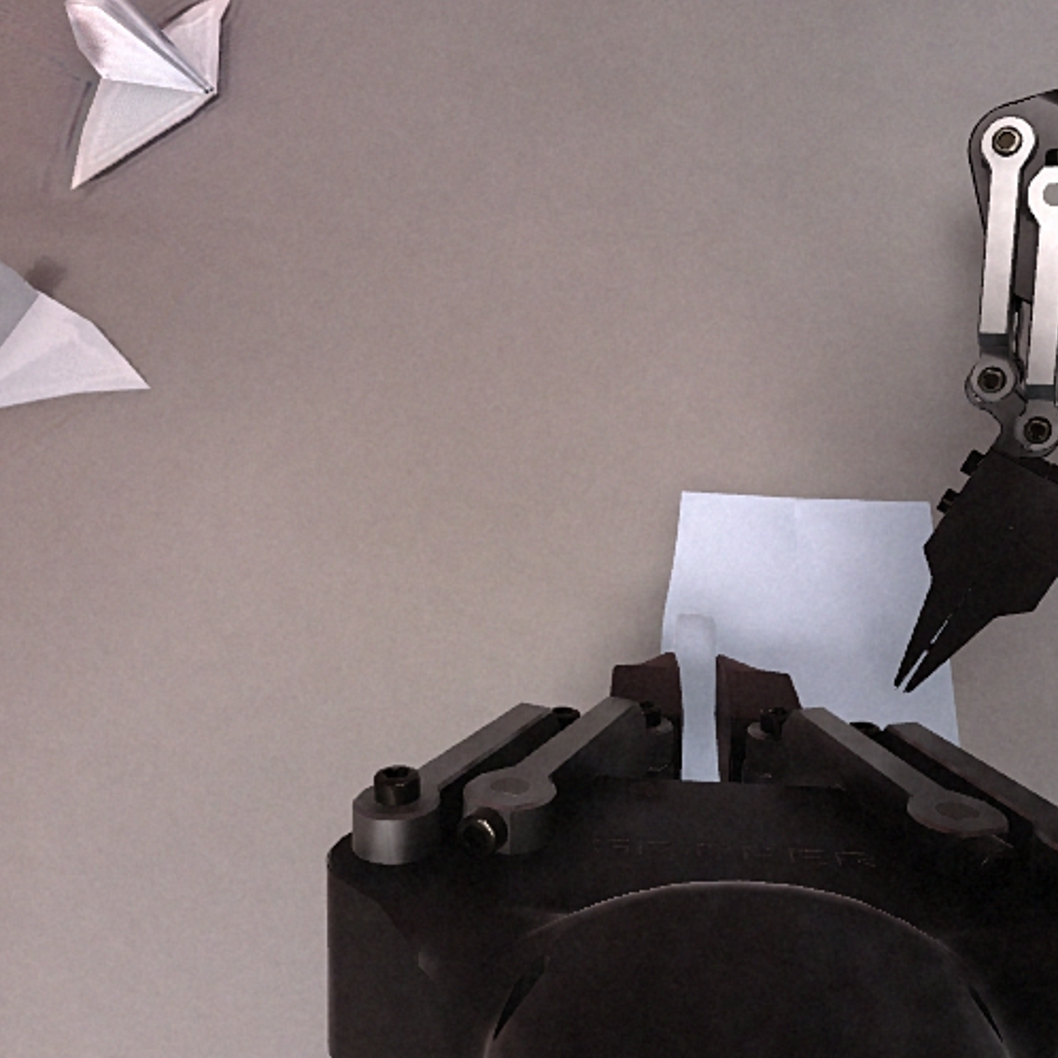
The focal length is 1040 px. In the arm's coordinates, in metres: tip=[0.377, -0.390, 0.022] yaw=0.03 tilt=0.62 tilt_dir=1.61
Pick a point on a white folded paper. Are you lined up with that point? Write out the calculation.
White folded paper: at (20, 353)
Going straight down, the gripper lands at: (690, 682)
Offset right in the picture ≈ -0.191 m
Offset up in the picture ≈ 0.087 m
Picture right, in the arm's axes = (cos(yaw), sin(yaw)) = (cos(0.03), sin(0.03)) = (1.000, 0.030)
Picture up, in the arm's axes = (-sin(yaw), cos(yaw)) = (-0.030, 1.000)
Move = offset right * picture right + offset up * picture up = -0.191 * (1.000, 0.030) + 0.087 * (-0.030, 1.000) = (-0.194, 0.081) m
Target = tip + move = (0.377, -0.390) + (-0.194, 0.081) = (0.183, -0.309) m
Distance to move = sqrt((-0.194)^2 + 0.081^2) = 0.210 m
Lined up (within 0.02 m)? 0.210 >= 0.02, so no
